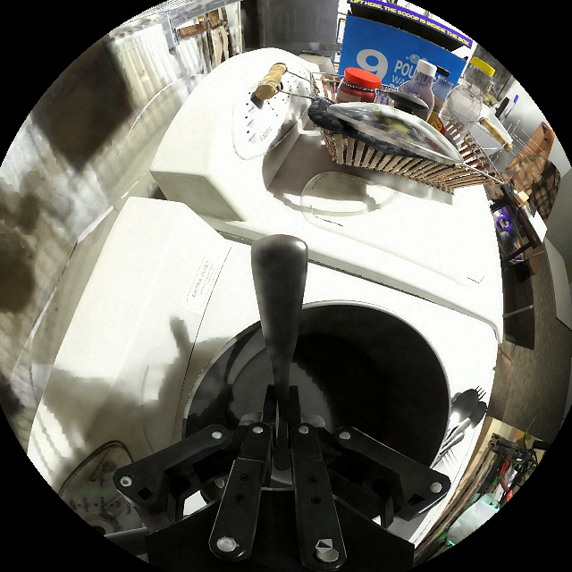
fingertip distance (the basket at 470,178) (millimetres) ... 395
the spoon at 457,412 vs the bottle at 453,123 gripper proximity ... spoon
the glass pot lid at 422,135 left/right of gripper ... right
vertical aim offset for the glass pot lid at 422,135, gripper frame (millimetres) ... up by 216
